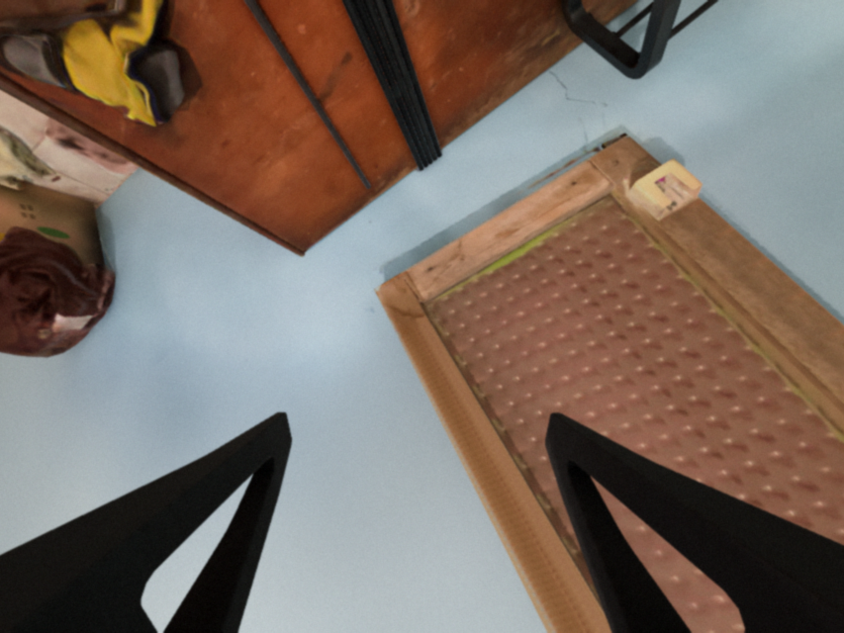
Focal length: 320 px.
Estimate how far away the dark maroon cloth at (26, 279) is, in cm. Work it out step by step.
Real span ≈ 37.1 cm
Edge pixels: (8, 353), (38, 232)
Span in the image = √((38 − 8)² + (353 − 232)²) = 125 px
Distance = focal length × real span / span in the image = 320 × 37.1 / 125 = 95.0 cm
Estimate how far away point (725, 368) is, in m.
0.435
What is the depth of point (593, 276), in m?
0.515
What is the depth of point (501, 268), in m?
0.572
